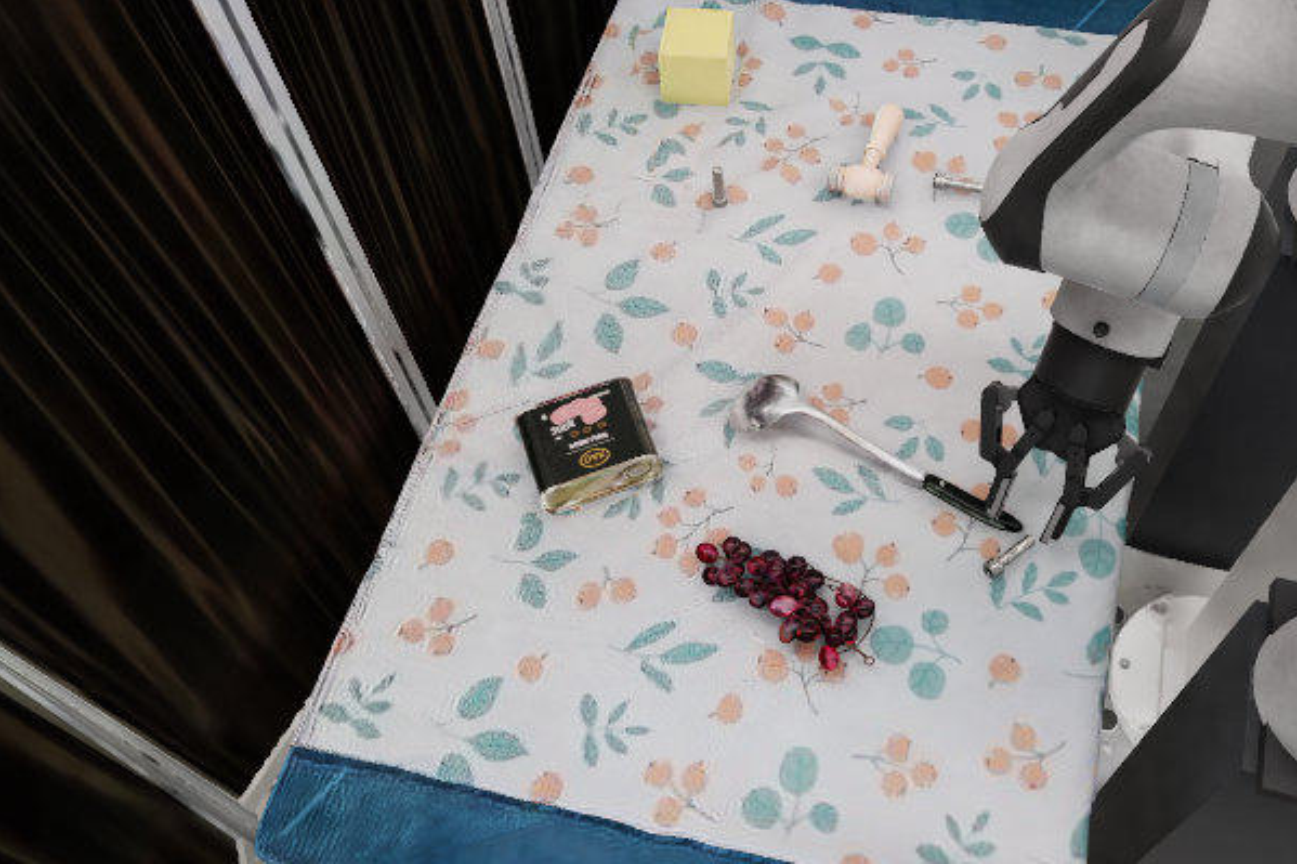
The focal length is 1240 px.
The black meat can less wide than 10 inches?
yes
